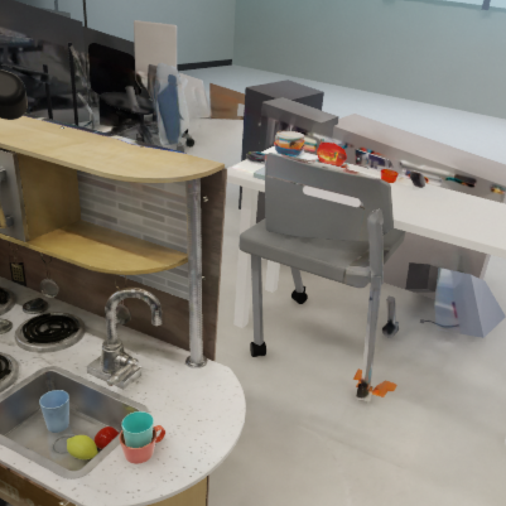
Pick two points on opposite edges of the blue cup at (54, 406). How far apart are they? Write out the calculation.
Actual size ≈ 7.7 cm
Edge pixels: (54, 389), (54, 432)
Apparent size = 432 − 389 = 43 px
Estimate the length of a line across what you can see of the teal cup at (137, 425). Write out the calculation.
Actual size ≈ 5.7 cm
Edge pixels: (137, 411), (137, 447)
Apparent size = 447 − 411 = 36 px
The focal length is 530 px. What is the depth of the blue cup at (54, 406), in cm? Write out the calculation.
Depth = focal length × actual size ÷ apparent size = 530 × 7.7 ÷ 43 = 94.9 cm
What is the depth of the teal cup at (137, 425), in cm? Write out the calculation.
Depth = focal length × actual size ÷ apparent size = 530 × 5.7 ÷ 36 = 83.9 cm
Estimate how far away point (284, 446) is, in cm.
166.4
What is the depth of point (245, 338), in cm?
213.5
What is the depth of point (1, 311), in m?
1.163
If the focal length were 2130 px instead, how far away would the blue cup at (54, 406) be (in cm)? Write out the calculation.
Depth = focal length × actual size ÷ apparent size = 2130 × 7.7 ÷ 43 = 381.4 cm
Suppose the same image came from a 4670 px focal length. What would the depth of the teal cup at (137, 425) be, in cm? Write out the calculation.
Depth = focal length × actual size ÷ apparent size = 4670 × 5.7 ÷ 36 = 739.4 cm
